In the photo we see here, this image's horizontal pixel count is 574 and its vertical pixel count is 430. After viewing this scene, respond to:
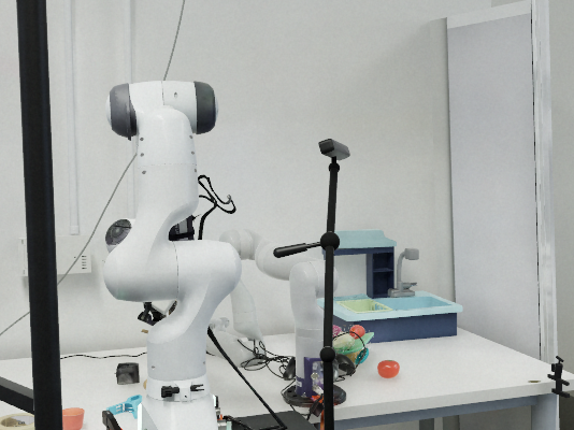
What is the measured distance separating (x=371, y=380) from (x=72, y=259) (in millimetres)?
948

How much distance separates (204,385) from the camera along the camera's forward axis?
1.602 metres

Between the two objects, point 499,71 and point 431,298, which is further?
point 431,298

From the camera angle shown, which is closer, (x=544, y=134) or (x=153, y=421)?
(x=153, y=421)

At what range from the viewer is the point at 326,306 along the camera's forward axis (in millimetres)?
1752

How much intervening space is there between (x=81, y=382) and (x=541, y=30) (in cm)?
163.6

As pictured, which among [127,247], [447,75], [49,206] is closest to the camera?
[49,206]

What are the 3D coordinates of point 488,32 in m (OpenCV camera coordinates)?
(0.629, -0.569, 2.746)

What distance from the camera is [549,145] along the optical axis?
8.360ft

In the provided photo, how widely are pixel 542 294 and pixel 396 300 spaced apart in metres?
0.510

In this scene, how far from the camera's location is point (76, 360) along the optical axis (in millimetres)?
2577

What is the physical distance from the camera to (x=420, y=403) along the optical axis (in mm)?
2216

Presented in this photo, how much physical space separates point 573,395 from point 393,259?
2.429 ft

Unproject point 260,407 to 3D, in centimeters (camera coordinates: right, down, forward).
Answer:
(-6.5, 47.6, 213.7)

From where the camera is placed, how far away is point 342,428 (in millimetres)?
2194

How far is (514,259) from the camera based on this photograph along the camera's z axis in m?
2.741

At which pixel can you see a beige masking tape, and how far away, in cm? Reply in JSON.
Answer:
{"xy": [8, 421], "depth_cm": 199.3}

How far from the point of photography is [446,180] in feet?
9.955
